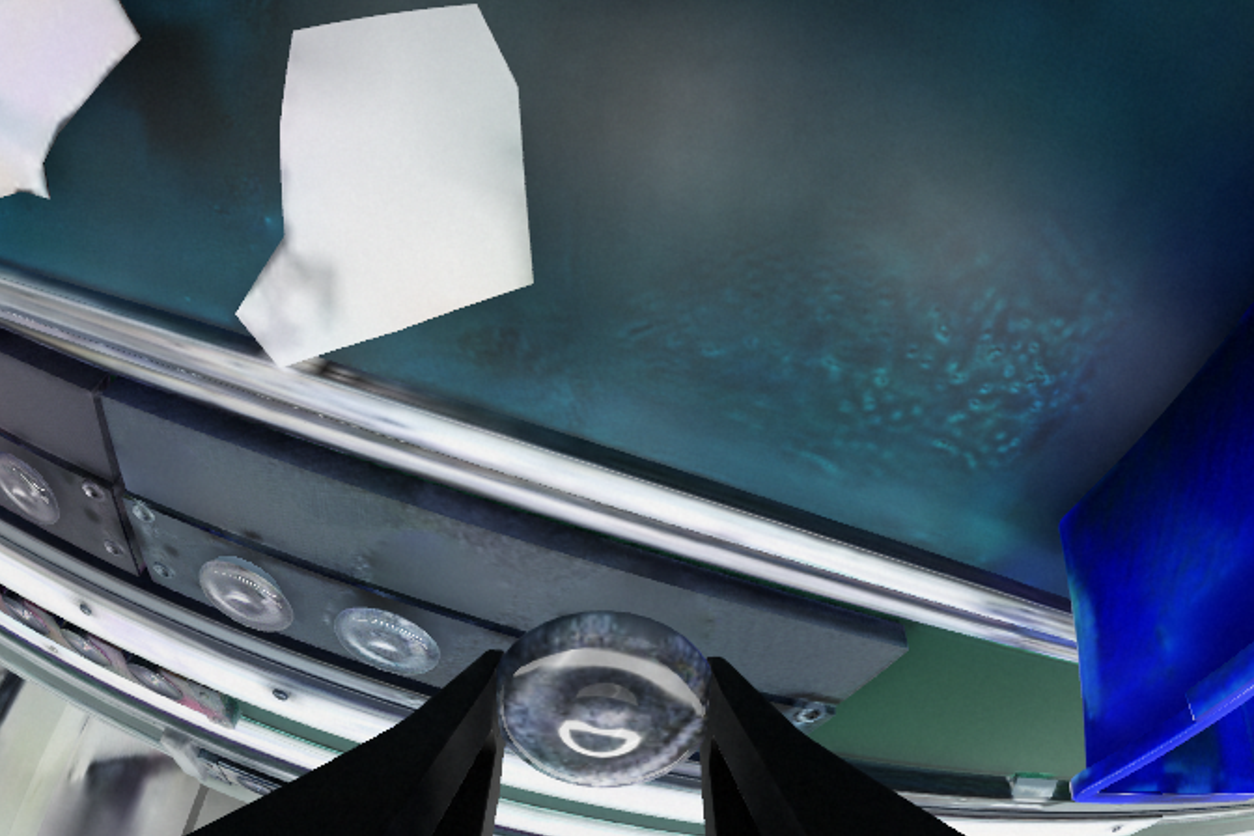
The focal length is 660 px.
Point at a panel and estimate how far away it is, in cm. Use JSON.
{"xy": [221, 710], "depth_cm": 31.8}
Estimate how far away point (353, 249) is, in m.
0.133
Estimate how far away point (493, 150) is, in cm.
11.6
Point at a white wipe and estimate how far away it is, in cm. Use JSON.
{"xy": [361, 152], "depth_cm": 11.7}
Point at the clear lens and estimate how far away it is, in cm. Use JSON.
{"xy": [607, 698], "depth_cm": 10.2}
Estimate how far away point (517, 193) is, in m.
0.122
